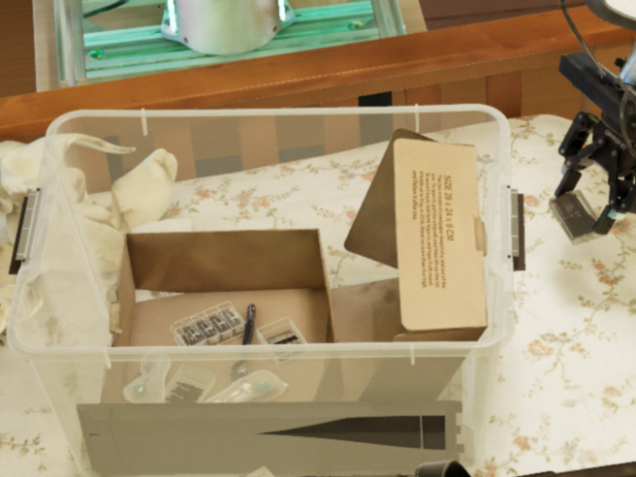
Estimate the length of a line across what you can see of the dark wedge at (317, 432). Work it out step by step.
Actual size ≈ 17.7 cm
Edge pixels: (262, 432), (420, 432)
Size in the image = 420 − 262 = 158 px
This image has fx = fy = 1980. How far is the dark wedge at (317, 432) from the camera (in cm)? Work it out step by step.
Depth = focal length × actual size ÷ size in the image = 1980 × 17.7 ÷ 158 = 221.8 cm
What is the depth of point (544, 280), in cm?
248.5
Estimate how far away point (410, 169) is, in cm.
225.3
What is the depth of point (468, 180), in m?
2.262
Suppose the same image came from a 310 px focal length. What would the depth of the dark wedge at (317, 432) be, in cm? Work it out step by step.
Depth = focal length × actual size ÷ size in the image = 310 × 17.7 ÷ 158 = 34.7 cm
